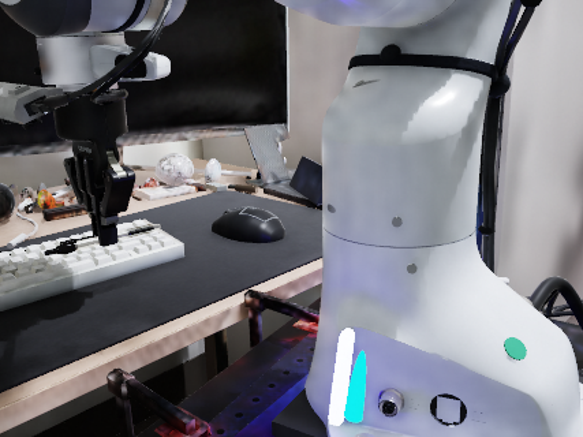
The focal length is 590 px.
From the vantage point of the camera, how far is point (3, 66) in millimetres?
1005

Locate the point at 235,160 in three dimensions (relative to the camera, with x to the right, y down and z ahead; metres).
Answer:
(-0.152, -0.158, 1.591)

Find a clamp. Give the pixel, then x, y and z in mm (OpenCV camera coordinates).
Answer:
[189, 426], at (-80, 163, 458)

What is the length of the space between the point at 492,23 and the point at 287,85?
943 mm

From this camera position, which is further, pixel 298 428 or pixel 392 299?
pixel 298 428

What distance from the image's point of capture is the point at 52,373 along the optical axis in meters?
0.545

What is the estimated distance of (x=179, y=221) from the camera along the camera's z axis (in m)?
0.984

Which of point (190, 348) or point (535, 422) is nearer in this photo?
point (535, 422)

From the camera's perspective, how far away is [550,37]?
1.620m

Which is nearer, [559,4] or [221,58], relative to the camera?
[221,58]

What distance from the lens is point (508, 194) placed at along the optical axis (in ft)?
5.261

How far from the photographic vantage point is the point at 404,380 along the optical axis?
15.25 inches

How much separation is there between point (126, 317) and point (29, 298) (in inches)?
5.25

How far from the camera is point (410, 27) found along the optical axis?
15.55 inches

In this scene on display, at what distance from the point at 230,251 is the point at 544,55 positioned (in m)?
1.205

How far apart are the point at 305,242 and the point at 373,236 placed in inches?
19.07

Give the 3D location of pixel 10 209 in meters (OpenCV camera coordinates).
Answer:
(-0.490, -0.015, 1.020)

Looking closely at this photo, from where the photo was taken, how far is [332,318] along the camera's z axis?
1.355ft
